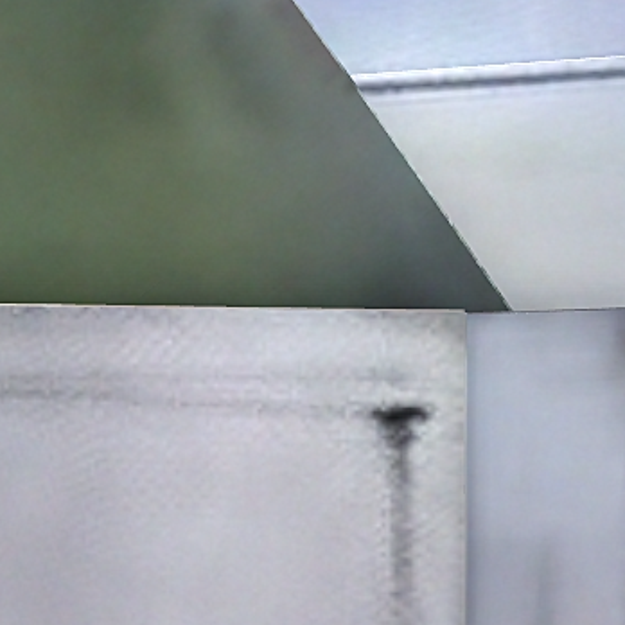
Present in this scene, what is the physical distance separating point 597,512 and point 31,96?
89 millimetres

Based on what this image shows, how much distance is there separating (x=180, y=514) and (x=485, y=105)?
6.2 centimetres

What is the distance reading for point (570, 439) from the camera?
163 millimetres

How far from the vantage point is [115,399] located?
17.3cm

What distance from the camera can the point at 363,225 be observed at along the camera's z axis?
17.4cm

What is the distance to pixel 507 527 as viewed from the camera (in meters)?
0.163

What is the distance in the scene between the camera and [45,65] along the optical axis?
185 millimetres

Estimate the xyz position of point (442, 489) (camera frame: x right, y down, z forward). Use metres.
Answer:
(0.015, 0.021, 0.163)

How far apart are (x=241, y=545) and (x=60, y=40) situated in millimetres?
69

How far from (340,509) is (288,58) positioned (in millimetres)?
56

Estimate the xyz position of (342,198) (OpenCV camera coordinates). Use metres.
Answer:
(0.004, -0.014, 0.175)

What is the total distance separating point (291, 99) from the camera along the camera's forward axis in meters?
0.177

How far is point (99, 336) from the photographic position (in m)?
0.174

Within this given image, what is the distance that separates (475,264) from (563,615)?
0.043 m

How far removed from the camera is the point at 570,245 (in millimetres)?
170

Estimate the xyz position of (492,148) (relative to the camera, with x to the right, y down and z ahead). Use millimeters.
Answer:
(22, -20, 173)

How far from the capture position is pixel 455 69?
176mm
